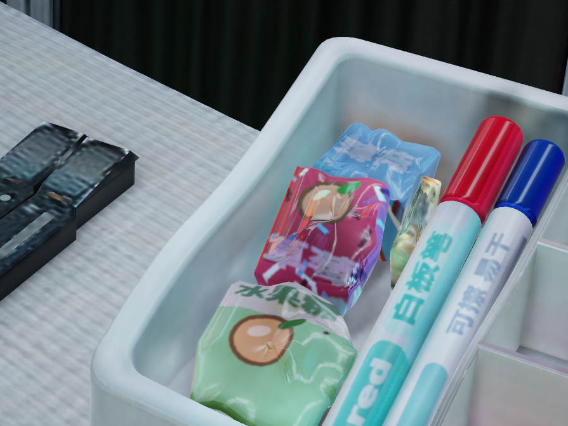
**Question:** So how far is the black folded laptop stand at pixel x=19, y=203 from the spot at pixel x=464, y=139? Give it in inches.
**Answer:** 14.5 in

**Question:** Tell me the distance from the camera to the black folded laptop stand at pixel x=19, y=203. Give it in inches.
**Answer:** 33.2 in

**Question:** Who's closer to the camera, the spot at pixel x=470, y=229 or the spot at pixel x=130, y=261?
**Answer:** The spot at pixel x=470, y=229

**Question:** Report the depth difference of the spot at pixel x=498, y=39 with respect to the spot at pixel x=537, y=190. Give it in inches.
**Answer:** 33.3 in

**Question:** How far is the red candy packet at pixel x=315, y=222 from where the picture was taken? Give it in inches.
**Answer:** 19.1 in

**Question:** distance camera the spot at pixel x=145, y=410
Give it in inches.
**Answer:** 17.1 in

